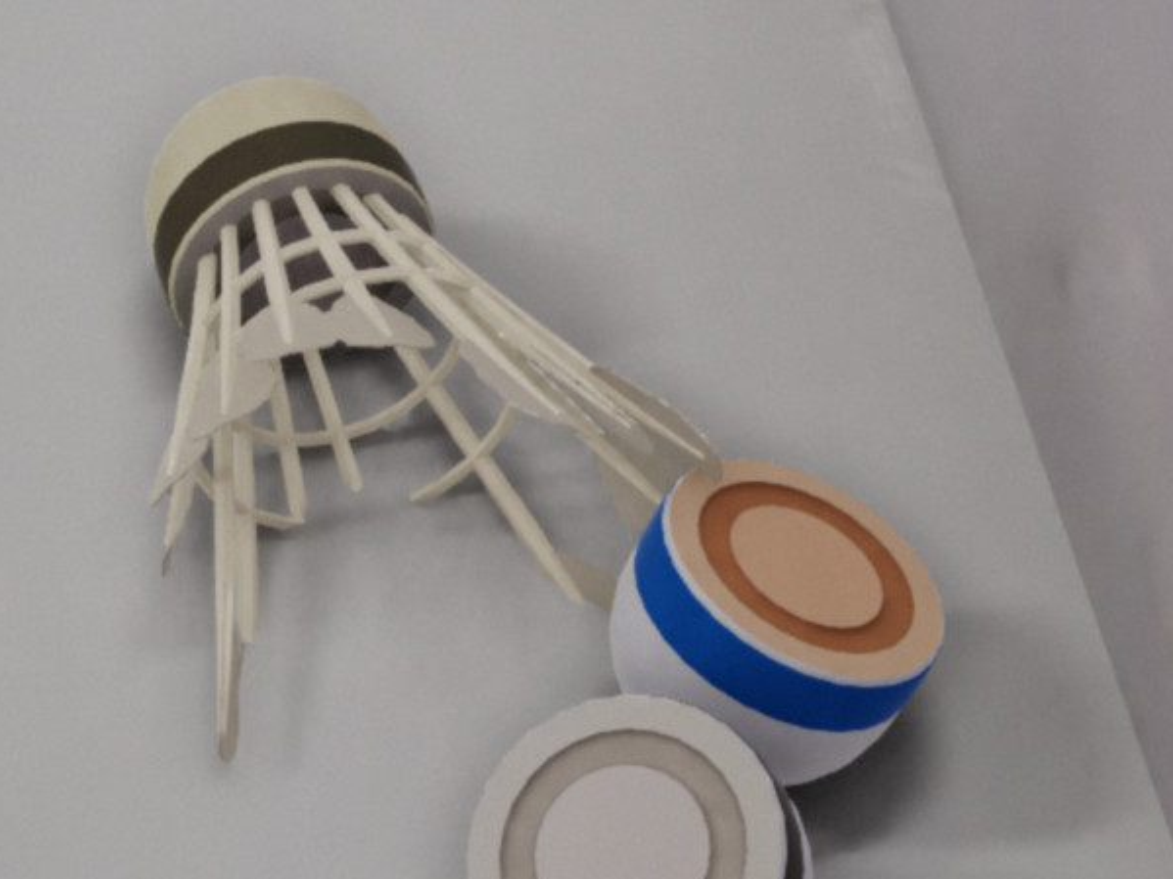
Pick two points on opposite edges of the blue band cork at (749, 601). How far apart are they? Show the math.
Physical span ≈ 2.6 cm
Edge pixels: (639, 538), (912, 696)
Span in the image = √((912 − 639)² + (696 − 538)²) = 315 px
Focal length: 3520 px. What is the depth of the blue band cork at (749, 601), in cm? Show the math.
Distance = focal length × physical span ÷ span in the image = 3520 × 2.6 ÷ 315 = 29.1 cm
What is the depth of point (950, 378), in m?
0.35
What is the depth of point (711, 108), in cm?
37.5
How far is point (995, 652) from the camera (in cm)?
32.2
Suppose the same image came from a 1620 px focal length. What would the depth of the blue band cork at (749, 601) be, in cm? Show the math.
Distance = focal length × physical span ÷ span in the image = 1620 × 2.6 ÷ 315 = 13.4 cm
